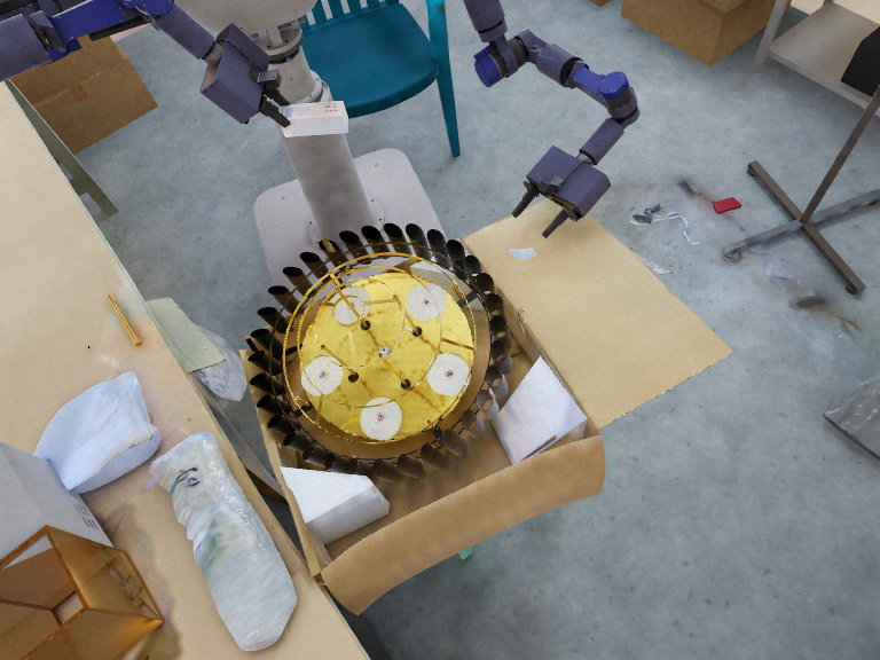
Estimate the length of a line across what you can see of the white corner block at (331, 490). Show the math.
Physical size ≈ 11.9 cm
Edge pixels: (299, 507), (362, 475)
Size in pixels = √((362 - 299)² + (507 - 475)²) = 71 px
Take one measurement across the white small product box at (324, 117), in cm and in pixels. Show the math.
Physical size ≈ 10.8 cm
Edge pixels: (288, 120), (348, 116)
Size in pixels = √((348 - 288)² + (120 - 116)²) = 60 px
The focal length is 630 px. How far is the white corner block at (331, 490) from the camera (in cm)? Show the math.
Depth = focal length × physical size / size in pixels = 630 × 11.9 / 71 = 105.6 cm
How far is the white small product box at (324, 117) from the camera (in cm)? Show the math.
Depth = focal length × physical size / size in pixels = 630 × 10.8 / 60 = 113.4 cm
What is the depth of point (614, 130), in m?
1.242
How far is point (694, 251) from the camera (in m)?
2.189
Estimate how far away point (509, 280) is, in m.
1.268
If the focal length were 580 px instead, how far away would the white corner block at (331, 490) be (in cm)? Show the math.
Depth = focal length × physical size / size in pixels = 580 × 11.9 / 71 = 97.2 cm
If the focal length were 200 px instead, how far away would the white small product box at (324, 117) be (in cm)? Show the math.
Depth = focal length × physical size / size in pixels = 200 × 10.8 / 60 = 36.0 cm
